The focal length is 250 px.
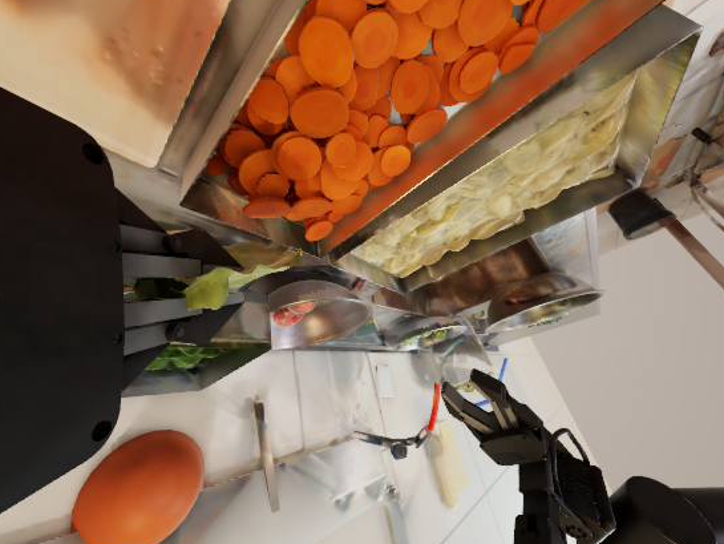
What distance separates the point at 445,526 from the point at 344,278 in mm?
867

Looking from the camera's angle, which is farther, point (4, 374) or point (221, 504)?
point (221, 504)

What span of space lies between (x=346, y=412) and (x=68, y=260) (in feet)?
2.487

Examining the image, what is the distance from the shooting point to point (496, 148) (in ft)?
0.825

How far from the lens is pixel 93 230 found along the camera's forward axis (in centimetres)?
6.1

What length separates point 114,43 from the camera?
6.36 inches

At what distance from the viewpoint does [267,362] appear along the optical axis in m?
0.603

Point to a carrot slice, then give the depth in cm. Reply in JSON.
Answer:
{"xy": [480, 28], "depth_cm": 19.6}

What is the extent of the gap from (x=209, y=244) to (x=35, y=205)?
0.247ft

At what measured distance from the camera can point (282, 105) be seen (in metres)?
0.199

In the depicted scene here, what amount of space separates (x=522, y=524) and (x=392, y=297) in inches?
20.48

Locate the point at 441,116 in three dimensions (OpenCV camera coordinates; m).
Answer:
(0.072, -0.140, 0.240)

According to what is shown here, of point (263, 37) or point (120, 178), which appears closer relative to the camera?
point (263, 37)

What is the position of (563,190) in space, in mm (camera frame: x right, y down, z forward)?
(299, -118, 393)

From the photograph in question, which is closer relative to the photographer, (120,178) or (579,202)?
(120,178)

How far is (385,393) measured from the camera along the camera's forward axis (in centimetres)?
84.6

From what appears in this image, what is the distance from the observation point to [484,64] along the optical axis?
8.54 inches

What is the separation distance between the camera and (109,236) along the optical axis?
0.065 metres
